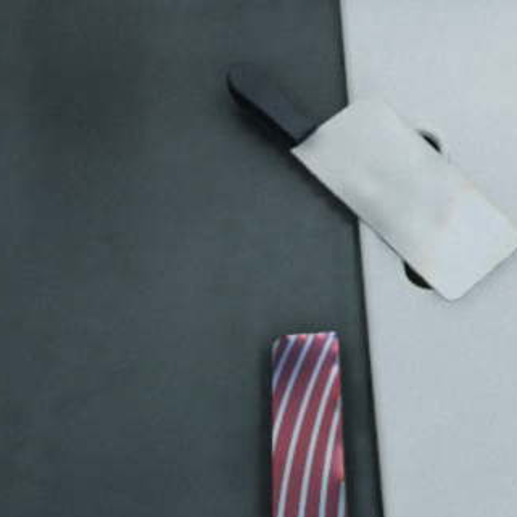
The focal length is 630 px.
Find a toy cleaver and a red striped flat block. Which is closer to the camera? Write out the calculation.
Toy cleaver: at (372, 152), depth ~ 27.9 cm
Red striped flat block: at (306, 398), depth ~ 23.0 cm
Compare the depths: 23.0 < 27.9
Answer: red striped flat block
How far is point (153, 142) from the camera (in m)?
0.299
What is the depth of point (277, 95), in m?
0.285
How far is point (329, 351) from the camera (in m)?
0.237
